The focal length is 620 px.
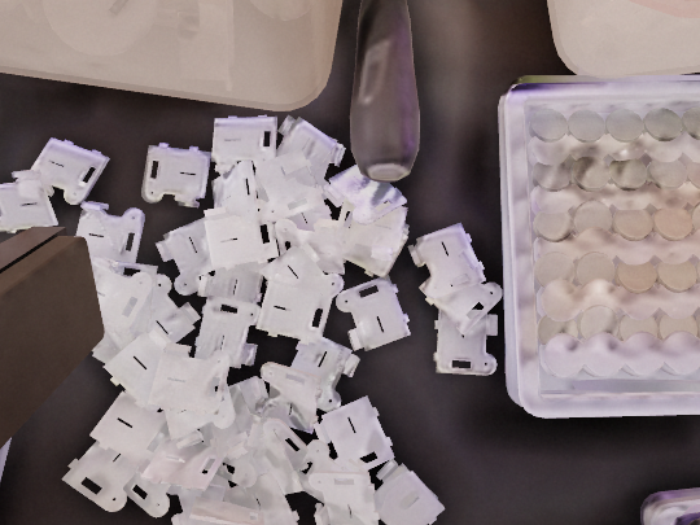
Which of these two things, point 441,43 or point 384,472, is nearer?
point 384,472

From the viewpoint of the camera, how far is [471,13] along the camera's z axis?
201 mm

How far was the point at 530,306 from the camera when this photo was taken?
0.169 metres

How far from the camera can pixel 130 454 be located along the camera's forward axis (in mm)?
186

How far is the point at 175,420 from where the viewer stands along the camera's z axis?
18.6 cm

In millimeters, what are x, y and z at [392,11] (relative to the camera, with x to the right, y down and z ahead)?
(13, -75, 186)

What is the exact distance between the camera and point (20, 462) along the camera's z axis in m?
0.196

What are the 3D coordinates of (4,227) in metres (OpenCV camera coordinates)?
(-0.107, -0.011, 0.203)

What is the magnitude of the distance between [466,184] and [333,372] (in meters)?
0.072

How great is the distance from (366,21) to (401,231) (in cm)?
6.4

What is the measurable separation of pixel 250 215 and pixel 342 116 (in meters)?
0.046

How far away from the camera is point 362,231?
0.188m

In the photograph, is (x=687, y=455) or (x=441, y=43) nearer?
(x=687, y=455)

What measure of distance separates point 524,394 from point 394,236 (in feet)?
0.195

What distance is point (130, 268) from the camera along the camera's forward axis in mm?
200

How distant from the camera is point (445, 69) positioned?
19.9 cm

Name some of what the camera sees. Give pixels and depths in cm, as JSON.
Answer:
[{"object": "flat whitish plastic plate", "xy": [189, 471], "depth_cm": 17.8}]
